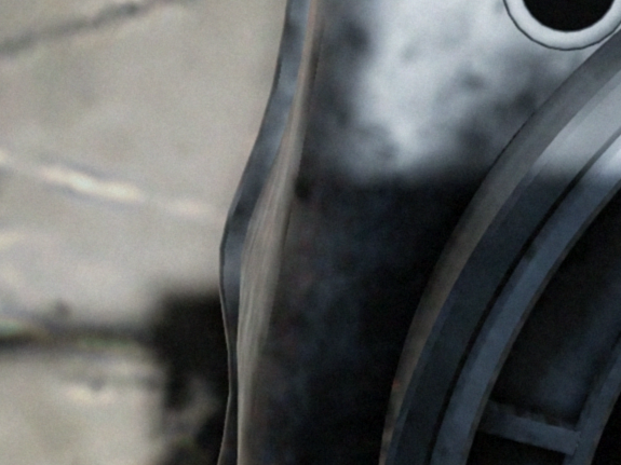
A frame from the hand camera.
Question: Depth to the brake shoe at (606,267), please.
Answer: 112 millimetres

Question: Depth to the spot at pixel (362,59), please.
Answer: 127 millimetres

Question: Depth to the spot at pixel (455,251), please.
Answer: 117 millimetres

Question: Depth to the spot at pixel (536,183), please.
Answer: 104 millimetres

